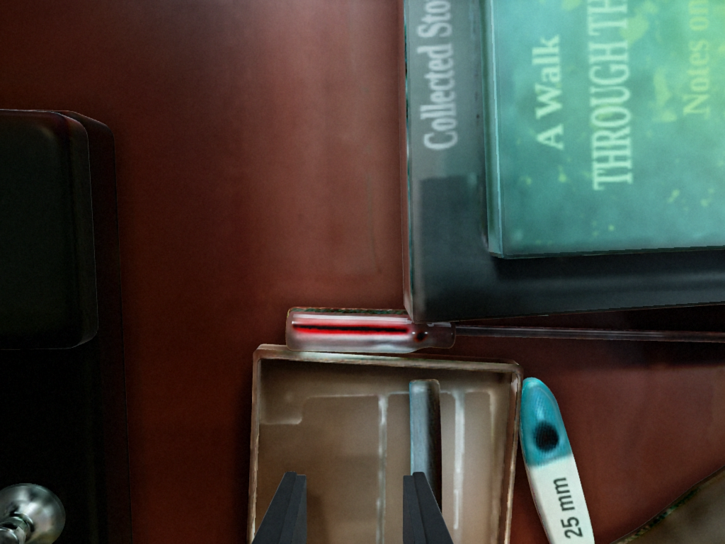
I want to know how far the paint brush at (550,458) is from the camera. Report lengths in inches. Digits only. 7.8
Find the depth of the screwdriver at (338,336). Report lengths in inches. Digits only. 7.4
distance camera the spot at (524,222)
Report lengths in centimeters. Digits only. 15.1
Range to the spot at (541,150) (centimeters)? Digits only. 14.9
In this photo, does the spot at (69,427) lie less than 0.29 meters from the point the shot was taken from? Yep.
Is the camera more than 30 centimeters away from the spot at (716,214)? Nope.
